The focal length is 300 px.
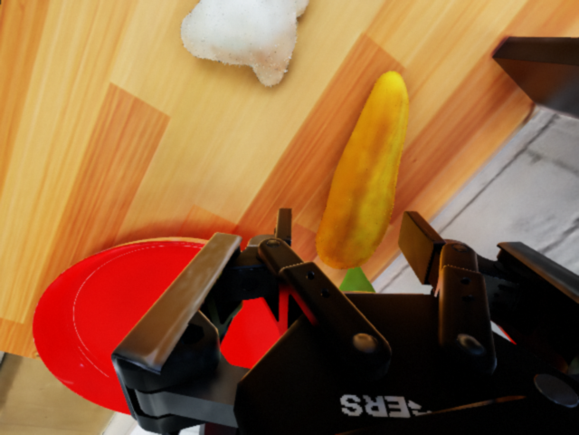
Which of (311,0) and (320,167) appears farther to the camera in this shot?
(320,167)

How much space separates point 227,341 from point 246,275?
14.7 centimetres

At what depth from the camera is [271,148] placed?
0.169m

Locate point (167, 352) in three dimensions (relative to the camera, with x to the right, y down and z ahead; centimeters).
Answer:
(-2.8, 3.1, 7.0)

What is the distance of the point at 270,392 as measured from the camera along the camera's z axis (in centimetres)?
6.6

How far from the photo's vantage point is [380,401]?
6.4 cm

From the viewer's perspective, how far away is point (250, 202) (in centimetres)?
18.4

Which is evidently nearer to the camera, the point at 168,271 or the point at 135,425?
the point at 168,271

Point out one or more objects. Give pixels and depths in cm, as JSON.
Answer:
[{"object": "toy carrot", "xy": [361, 165], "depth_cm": 14.9}, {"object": "white plush toy", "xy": [267, 26], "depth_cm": 10.7}]

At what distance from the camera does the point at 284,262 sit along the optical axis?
0.106 meters

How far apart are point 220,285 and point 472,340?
0.081 m

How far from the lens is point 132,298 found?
0.207m

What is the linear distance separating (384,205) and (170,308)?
0.114 metres

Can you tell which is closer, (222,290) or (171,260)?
(222,290)

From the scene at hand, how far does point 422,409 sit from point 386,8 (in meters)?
0.159

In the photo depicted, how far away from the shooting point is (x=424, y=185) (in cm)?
19.1

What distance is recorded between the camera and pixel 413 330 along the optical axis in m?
0.082

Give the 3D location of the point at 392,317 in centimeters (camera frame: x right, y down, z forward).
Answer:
(3.0, 2.9, 8.7)
